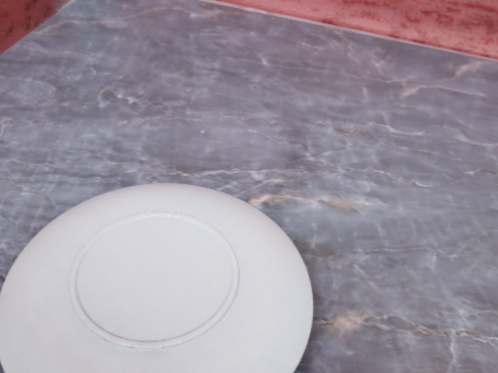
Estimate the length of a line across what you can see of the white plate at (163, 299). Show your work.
Physical span ≈ 17.8 cm
Edge pixels: (0, 294), (312, 294)
Apparent span = 312 − 0 = 312 px
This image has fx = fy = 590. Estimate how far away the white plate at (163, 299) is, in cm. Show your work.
Depth = focal length × physical span ÷ apparent span = 590 × 17.8 ÷ 312 = 33.7 cm
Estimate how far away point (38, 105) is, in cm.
51.9
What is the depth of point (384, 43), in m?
0.600
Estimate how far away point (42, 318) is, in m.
0.315
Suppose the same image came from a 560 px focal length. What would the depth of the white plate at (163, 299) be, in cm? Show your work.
Depth = focal length × physical span ÷ apparent span = 560 × 17.8 ÷ 312 = 31.9 cm
